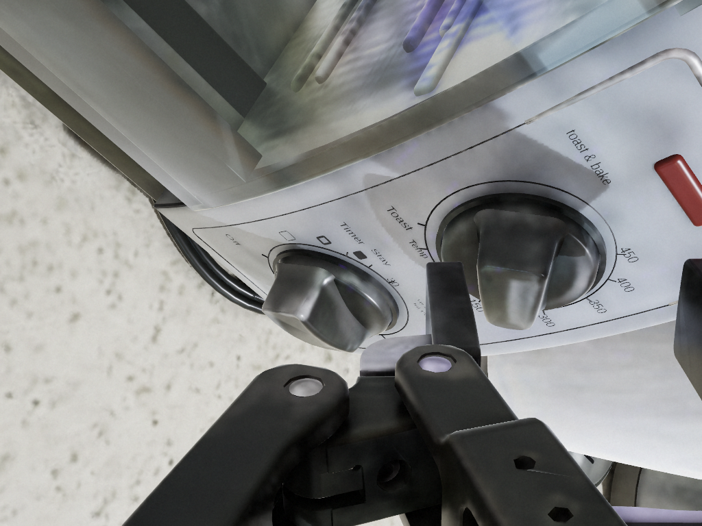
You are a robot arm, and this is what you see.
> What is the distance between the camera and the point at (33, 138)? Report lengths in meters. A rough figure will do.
0.26
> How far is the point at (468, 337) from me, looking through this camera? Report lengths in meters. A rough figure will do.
0.13
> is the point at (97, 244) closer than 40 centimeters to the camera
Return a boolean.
true
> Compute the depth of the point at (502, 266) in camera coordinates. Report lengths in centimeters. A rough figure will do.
17
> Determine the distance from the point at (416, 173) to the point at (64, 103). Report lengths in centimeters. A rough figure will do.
12
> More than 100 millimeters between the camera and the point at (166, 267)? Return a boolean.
true
